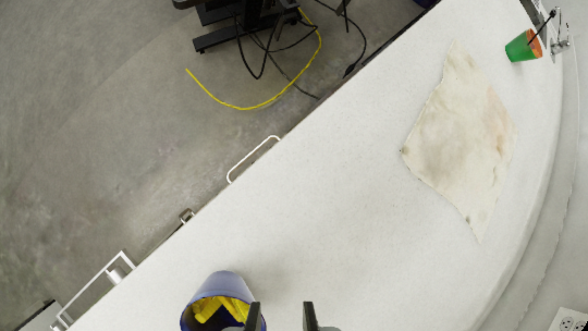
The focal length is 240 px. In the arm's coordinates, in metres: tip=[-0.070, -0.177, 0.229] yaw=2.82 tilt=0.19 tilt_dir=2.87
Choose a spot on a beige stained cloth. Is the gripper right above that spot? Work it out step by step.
Beige stained cloth: pixel (462, 145)
Going straight down, the gripper lands at: (261, 250)
Offset right in the image ≈ 0.331 m
Offset up in the image ≈ 0.128 m
Image right, in the arm's axes = (cos(yaw), sin(yaw)) = (cos(2.82), sin(2.82)) = (-0.949, 0.316)
Image up, in the arm's axes = (-sin(yaw), cos(yaw)) = (-0.316, -0.949)
Move = offset right × image right + offset up × image up = 0.331 × (-0.949, 0.316) + 0.128 × (-0.316, -0.949) = (-0.355, -0.017) m
Target = tip + move = (-0.070, -0.177) + (-0.355, -0.017) = (-0.425, -0.194) m
Distance to move = √((-0.355)² + (-0.017)²) = 0.355 m
Lined up (within 0.02 m)? 0.355 ≥ 0.02, so no
